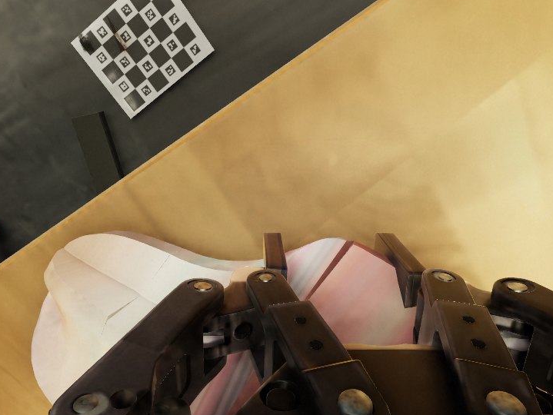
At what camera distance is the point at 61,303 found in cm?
14.1

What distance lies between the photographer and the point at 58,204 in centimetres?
108.1

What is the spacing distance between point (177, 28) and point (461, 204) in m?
0.925

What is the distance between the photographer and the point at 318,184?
0.176 m

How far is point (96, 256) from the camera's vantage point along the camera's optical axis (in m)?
0.160

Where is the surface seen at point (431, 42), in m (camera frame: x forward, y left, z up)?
(0.160, -0.057, 0.061)

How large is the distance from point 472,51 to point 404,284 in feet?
0.305

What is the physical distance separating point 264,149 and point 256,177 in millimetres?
12

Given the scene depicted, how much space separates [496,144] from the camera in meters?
0.174

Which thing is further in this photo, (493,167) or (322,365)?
(493,167)

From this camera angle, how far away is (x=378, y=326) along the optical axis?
136 mm

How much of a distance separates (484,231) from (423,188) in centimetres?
3.6

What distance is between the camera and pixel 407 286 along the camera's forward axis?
0.136 m

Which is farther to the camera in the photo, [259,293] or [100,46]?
[100,46]

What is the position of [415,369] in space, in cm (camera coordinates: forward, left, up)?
(9.0, -3.0, -3.5)

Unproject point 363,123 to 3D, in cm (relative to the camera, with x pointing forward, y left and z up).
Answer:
(16.9, -3.4, 3.3)

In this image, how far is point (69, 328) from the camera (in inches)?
5.90

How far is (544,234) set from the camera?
7.42 inches

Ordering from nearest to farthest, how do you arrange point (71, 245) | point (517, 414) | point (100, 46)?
point (517, 414), point (71, 245), point (100, 46)

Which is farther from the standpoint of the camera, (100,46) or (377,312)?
(100,46)

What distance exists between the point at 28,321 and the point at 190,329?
0.449 feet

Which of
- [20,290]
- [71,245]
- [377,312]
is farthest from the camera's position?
[20,290]

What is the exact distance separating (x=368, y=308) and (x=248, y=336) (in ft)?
0.141
